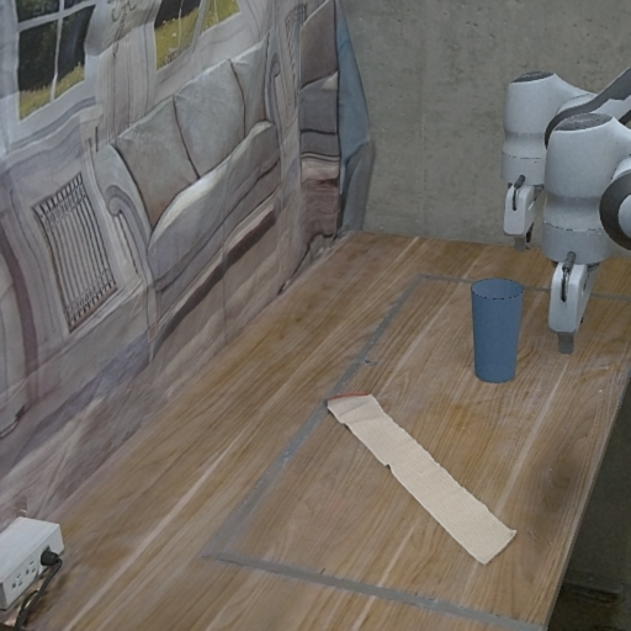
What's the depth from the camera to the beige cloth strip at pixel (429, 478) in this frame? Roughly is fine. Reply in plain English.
Along the camera's viewing axis, the beige cloth strip at pixel (429, 478) is 6 ft out.
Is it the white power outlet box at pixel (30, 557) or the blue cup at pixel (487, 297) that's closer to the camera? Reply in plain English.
Between the white power outlet box at pixel (30, 557) and the blue cup at pixel (487, 297), the one that comes first in depth is the white power outlet box.
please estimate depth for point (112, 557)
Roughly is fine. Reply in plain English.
Judging by eye, point (112, 557) is 5 ft from the camera.
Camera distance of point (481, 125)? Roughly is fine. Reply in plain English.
The distance from the camera to point (481, 125) is 8 ft.
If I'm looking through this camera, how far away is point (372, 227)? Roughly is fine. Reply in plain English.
The estimated depth of point (372, 227) from the camera is 9 ft.
